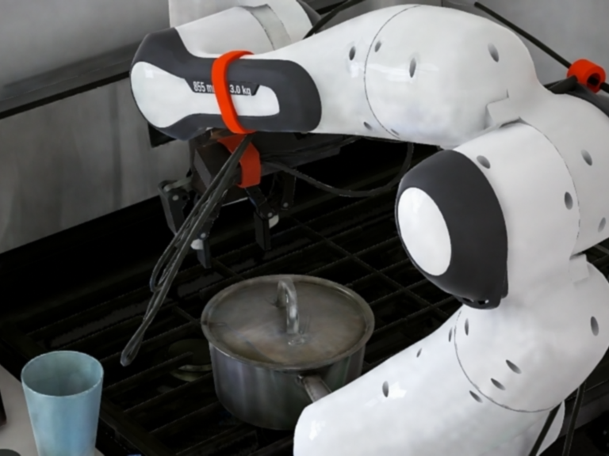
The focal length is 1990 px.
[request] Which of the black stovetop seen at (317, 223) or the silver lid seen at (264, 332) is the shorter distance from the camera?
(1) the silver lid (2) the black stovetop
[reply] 1
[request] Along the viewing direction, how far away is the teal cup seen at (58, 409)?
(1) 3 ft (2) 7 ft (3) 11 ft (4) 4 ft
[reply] 2
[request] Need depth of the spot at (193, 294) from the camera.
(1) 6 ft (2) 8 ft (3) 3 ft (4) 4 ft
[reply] 2
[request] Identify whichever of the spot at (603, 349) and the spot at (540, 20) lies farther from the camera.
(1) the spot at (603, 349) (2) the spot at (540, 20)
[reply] 2
